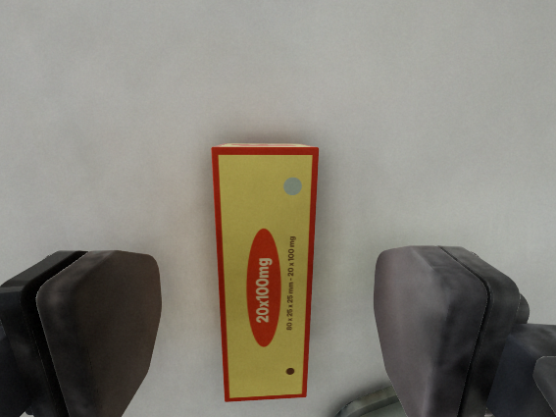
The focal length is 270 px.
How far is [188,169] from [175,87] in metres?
0.026

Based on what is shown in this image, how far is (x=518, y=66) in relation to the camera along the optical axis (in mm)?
91

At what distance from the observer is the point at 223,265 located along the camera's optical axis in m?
0.074

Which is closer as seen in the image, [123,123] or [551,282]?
[123,123]

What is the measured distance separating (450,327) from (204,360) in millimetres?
100

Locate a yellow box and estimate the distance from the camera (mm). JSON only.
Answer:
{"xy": [247, 198], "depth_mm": 70}

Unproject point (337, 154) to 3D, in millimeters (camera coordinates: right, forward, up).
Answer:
(21, 95, 19)

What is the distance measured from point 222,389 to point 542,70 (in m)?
0.173

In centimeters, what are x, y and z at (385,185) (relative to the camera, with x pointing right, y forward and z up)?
(3.9, 9.9, 0.8)

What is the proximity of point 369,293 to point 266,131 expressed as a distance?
0.251 ft

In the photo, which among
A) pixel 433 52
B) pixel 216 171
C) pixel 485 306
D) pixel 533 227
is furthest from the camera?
pixel 533 227

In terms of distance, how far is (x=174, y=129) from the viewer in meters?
0.088

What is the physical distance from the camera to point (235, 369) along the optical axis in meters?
0.084

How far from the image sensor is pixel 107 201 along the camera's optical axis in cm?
9.3

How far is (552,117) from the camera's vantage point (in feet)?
0.318

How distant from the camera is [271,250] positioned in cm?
7.4

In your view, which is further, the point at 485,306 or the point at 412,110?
the point at 412,110

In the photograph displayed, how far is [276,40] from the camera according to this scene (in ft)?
0.274
